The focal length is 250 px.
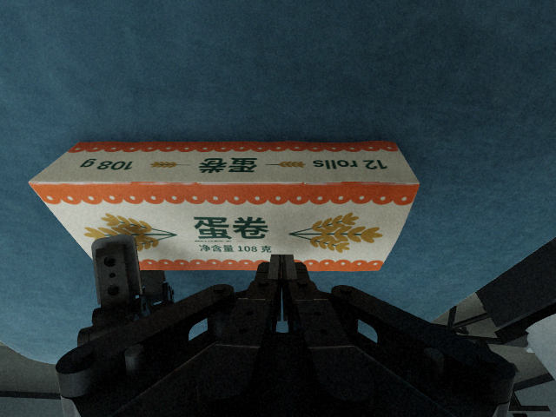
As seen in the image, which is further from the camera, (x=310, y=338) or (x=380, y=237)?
(x=380, y=237)

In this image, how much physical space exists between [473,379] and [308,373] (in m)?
0.044

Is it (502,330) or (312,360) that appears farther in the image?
(502,330)

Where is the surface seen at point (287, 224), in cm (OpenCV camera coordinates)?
(0.6, 1.0, 16.5)

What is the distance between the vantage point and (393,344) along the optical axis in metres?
0.086

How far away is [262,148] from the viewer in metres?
0.171

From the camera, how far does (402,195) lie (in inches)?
5.80

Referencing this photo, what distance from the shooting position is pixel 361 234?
0.564 feet

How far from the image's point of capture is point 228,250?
185mm

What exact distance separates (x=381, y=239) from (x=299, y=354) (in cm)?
12.2

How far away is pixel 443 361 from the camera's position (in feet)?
0.236

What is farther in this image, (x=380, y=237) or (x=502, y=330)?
(x=502, y=330)

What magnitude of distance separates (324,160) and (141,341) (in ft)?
0.421

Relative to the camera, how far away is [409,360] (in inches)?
3.29

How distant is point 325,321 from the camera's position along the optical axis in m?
0.079

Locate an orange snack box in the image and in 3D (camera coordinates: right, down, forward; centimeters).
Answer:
(325, 195), at (2.8, -0.8, 14.8)

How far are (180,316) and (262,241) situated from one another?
9.2 centimetres

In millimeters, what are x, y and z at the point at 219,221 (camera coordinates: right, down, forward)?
(-38, 9, 164)
